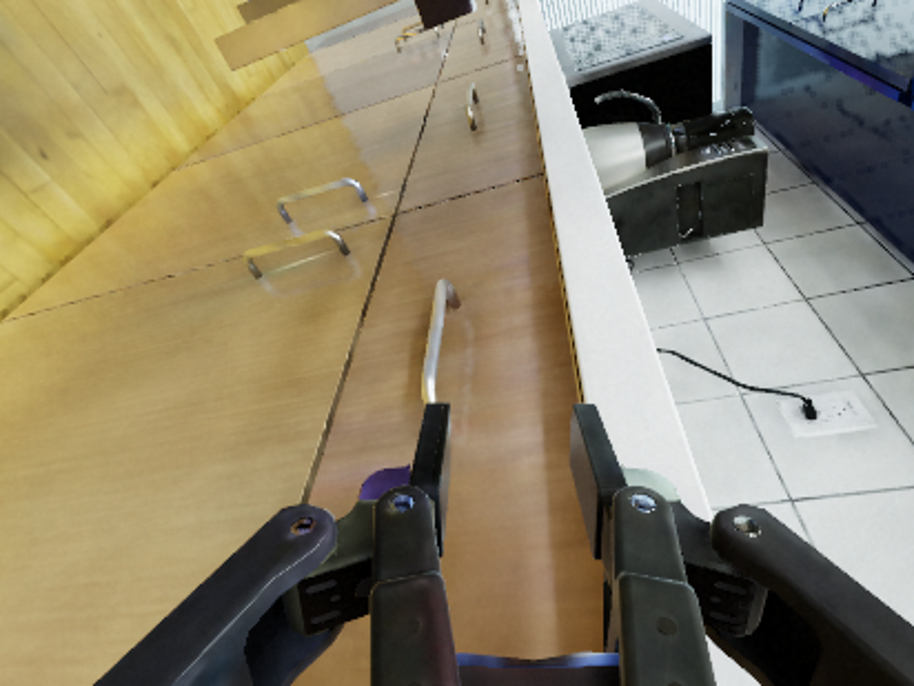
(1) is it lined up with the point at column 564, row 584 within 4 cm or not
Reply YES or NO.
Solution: NO
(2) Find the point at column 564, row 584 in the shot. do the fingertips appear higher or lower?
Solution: higher
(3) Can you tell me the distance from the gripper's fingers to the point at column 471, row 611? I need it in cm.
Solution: 10.4 cm
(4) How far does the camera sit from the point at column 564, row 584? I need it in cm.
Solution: 19.3 cm
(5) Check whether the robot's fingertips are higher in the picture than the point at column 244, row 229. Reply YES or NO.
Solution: NO
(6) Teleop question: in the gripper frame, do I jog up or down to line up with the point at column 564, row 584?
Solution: down
